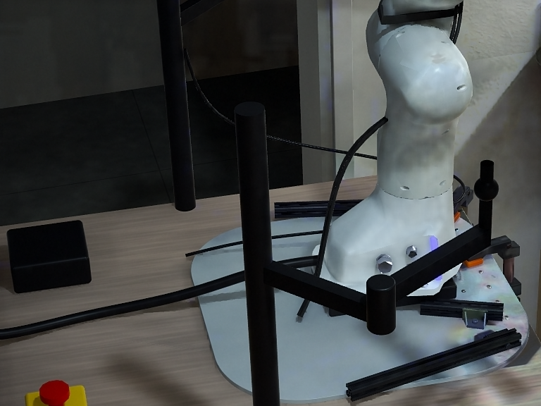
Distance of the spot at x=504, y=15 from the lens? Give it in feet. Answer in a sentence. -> In this image, the depth of the spot at x=504, y=15 is roughly 9.4 feet.
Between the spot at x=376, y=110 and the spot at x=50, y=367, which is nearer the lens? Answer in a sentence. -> In the depth comparison of the spot at x=50, y=367 and the spot at x=376, y=110, the closer one is the spot at x=50, y=367.
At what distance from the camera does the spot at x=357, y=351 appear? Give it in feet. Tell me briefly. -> The depth of the spot at x=357, y=351 is 7.2 feet.
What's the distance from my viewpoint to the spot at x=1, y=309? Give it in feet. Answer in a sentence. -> Looking through the camera, the spot at x=1, y=309 is about 7.6 feet away.
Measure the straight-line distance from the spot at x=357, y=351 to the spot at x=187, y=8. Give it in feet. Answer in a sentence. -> As the crow flies, the spot at x=357, y=351 to the spot at x=187, y=8 is 2.0 feet.
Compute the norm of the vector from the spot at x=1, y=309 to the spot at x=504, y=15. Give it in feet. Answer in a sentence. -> Between the spot at x=1, y=309 and the spot at x=504, y=15, the distance is 3.7 feet.
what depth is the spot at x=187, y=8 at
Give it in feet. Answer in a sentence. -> The z-distance from the camera to the spot at x=187, y=8 is 7.8 feet.
